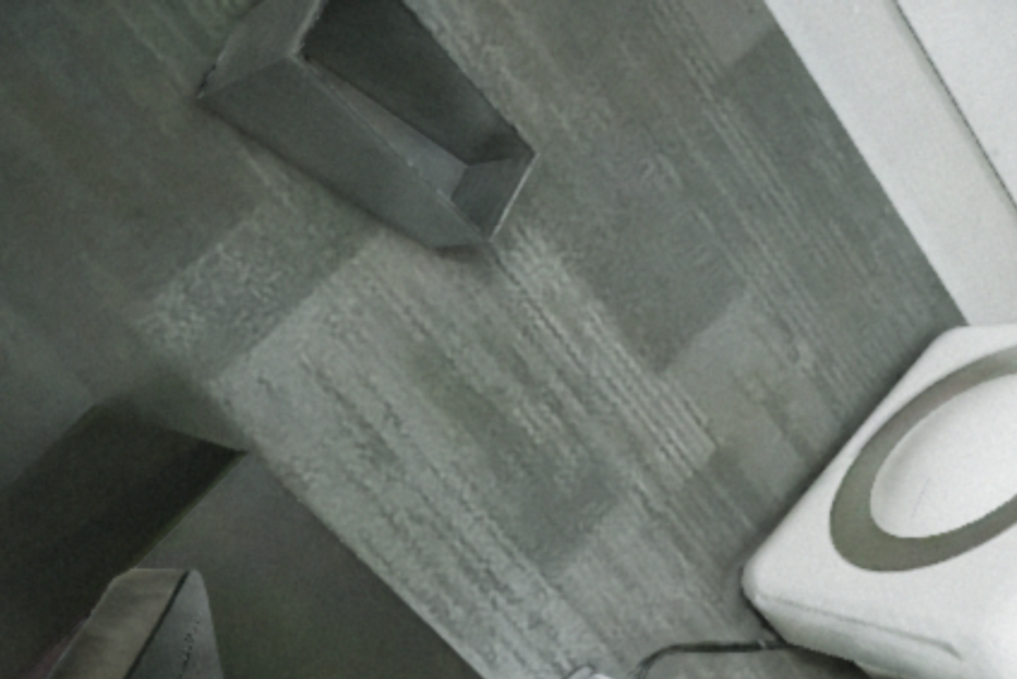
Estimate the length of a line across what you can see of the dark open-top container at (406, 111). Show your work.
Real size ≈ 27.5 cm
Edges: (244, 14), (520, 191)
Size in pixels = √((520 − 244)² + (191 − 14)²) = 328 px
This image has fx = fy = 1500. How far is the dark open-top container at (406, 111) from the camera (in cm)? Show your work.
Depth = focal length × real size / size in pixels = 1500 × 27.5 / 328 = 125.8 cm
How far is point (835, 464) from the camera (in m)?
1.672
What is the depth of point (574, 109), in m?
1.510
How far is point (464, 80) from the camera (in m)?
1.232
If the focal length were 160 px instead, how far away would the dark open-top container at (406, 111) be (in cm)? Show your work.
Depth = focal length × real size / size in pixels = 160 × 27.5 / 328 = 13.4 cm
